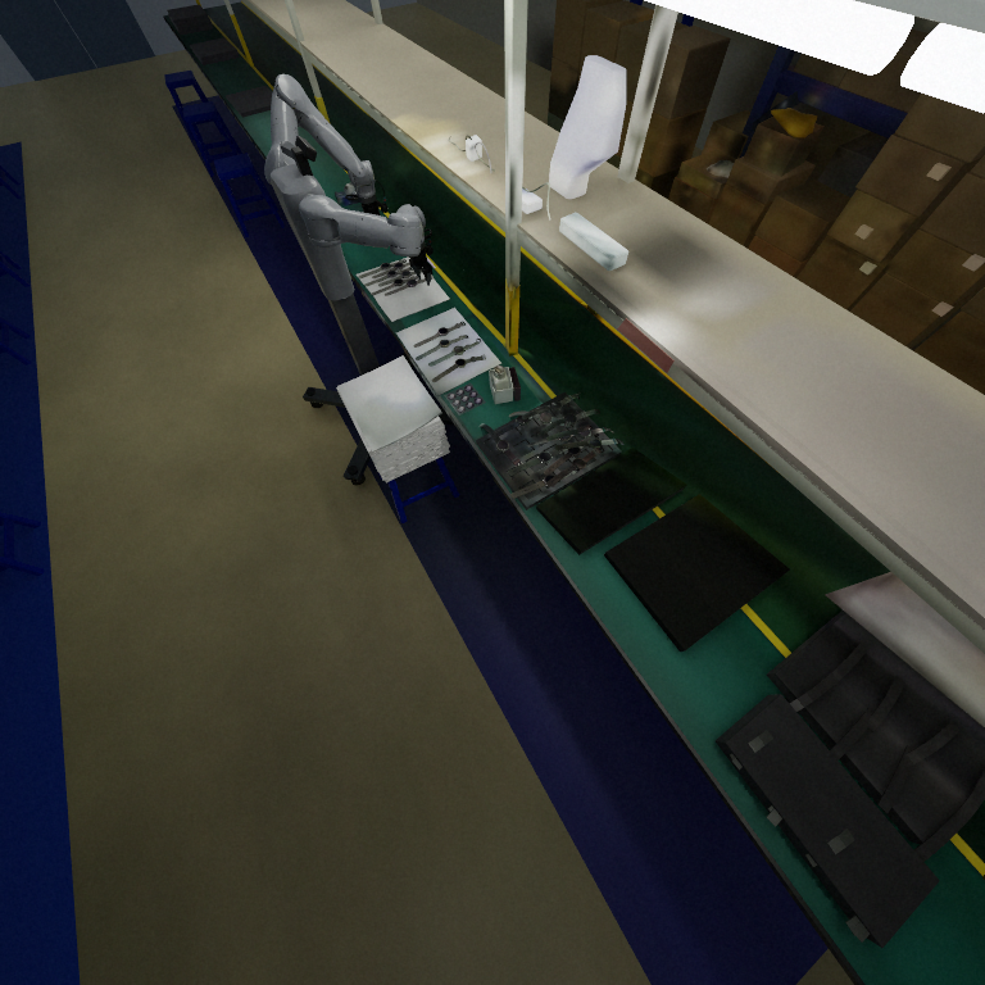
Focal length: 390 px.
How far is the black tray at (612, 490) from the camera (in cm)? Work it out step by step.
Physical size: about 21.9 cm
Edge pixels: (595, 470), (628, 523)
Size in pixels = sqrt((628 - 595)^2 + (523 - 470)^2) = 62 px
Distance from the camera = focal length * physical size / size in pixels = 390 * 21.9 / 62 = 137.8 cm
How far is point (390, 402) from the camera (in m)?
1.650
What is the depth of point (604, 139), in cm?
108.2
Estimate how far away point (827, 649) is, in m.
1.069
